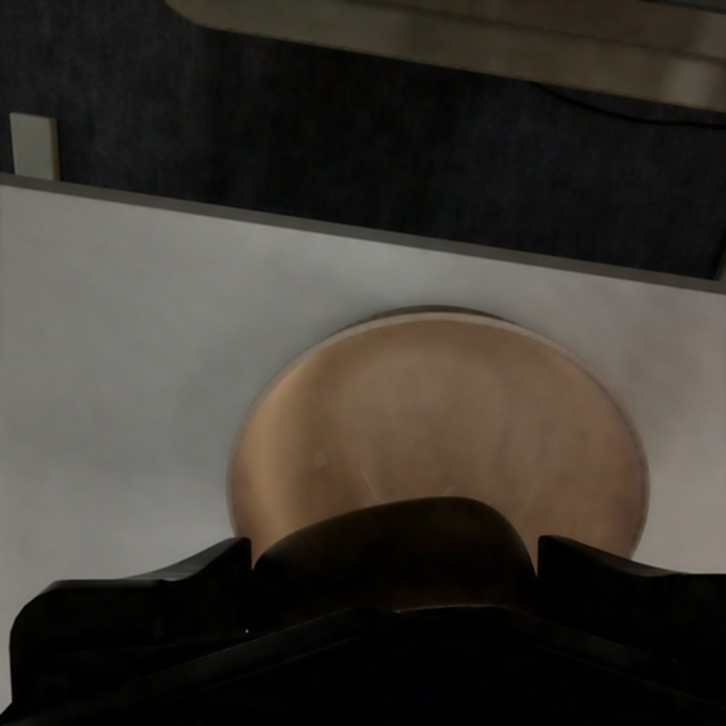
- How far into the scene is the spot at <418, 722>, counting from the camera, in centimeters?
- 6.3 centimeters
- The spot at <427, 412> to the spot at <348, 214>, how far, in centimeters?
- 76.1 centimeters
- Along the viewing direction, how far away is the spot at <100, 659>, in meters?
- 0.092 meters
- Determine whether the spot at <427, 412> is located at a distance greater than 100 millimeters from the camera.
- Yes
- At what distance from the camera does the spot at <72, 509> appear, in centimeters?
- 31.2 centimeters
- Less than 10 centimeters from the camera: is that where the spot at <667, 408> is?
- No
